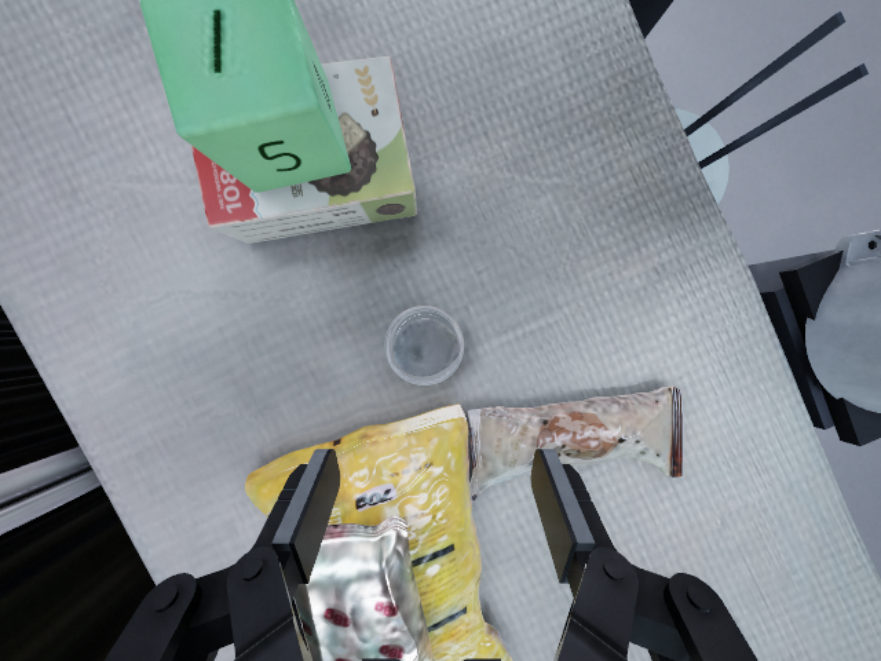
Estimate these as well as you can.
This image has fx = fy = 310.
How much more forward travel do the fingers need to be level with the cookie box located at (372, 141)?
Close to 16.5 centimetres.
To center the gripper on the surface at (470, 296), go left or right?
Right!
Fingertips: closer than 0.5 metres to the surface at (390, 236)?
Yep
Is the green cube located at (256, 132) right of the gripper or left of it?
The green cube located at (256, 132)? left.
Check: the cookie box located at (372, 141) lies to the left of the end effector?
Yep
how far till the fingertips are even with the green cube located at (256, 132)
That'd be 9.6 centimetres.
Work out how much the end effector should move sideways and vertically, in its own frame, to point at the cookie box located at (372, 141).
Move 4.7 centimetres to the left and 12.8 centimetres up.
